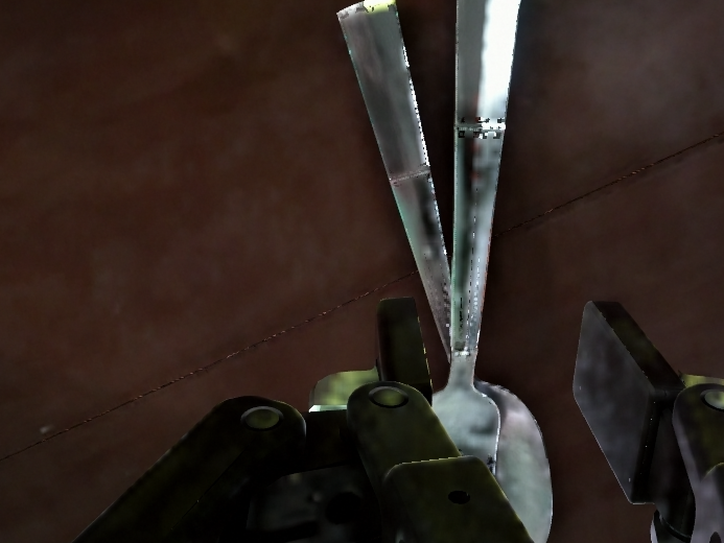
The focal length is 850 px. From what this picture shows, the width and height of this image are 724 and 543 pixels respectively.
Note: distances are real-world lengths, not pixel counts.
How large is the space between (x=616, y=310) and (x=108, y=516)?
10.2 centimetres

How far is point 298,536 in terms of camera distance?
118 millimetres

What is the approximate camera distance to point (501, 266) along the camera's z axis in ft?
0.778

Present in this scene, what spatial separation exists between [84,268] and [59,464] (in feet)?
0.200

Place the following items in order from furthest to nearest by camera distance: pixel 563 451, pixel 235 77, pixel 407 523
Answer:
pixel 563 451 > pixel 235 77 > pixel 407 523

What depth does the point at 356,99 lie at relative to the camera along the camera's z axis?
0.225 metres

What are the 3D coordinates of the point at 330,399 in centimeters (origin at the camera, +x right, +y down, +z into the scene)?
(-0.5, 2.0, 13.2)

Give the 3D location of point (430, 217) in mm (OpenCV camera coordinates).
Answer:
(18, -14, 225)

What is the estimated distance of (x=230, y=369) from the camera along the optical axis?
24.2cm

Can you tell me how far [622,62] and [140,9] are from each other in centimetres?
12.6

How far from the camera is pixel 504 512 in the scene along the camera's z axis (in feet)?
0.300

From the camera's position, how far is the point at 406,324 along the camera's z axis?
0.497 feet

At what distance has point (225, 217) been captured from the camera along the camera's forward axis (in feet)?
0.761

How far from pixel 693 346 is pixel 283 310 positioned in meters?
0.117

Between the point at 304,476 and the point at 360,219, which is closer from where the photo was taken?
the point at 304,476

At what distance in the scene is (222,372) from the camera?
0.795 feet
